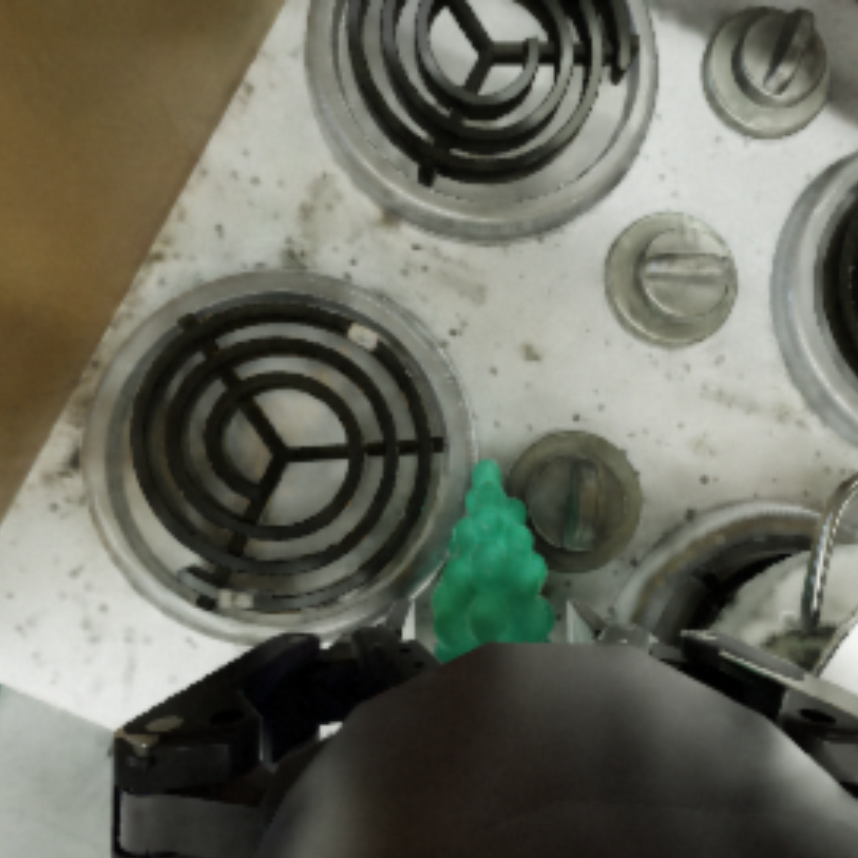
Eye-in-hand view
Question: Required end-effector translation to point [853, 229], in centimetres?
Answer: right: 13.9 cm, up: 14.7 cm, forward: 1.3 cm

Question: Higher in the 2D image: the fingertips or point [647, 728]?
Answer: the fingertips

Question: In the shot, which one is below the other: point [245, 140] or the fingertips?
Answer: the fingertips

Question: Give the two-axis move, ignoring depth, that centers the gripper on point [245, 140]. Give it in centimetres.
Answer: left: 8.9 cm, up: 17.7 cm

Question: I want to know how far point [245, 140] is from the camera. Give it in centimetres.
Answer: 20.5 cm

